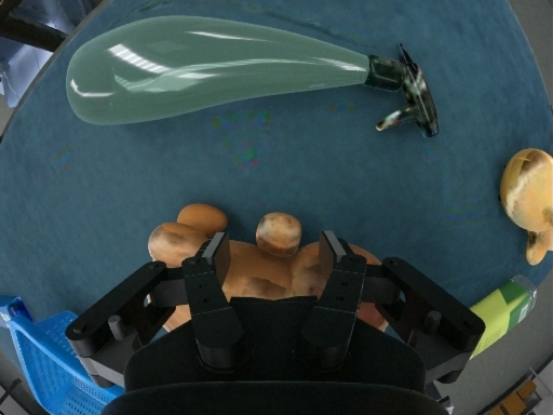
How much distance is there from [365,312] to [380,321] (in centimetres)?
2.0

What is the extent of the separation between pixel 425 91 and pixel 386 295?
0.174 metres

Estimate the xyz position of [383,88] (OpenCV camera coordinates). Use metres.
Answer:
(0.091, -0.101, 0.183)

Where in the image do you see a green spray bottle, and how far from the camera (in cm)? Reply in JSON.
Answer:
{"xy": [201, 76], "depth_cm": 14.0}

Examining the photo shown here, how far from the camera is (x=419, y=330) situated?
0.069m

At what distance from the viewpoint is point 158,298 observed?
101 millimetres

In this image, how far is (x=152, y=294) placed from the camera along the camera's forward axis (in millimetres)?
100

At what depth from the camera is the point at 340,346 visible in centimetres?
5.1

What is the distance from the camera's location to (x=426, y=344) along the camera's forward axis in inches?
2.44

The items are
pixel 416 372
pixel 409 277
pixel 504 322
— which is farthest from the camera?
pixel 504 322

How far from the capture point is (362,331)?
2.55 inches

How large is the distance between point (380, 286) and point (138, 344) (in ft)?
0.327

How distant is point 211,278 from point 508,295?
0.398 m

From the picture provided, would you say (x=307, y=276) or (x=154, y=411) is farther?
(x=307, y=276)

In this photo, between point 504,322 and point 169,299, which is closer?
point 169,299

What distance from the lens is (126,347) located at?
62 mm

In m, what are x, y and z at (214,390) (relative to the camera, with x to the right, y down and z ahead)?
(-0.007, 0.021, 0.023)

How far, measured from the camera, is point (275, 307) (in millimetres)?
79
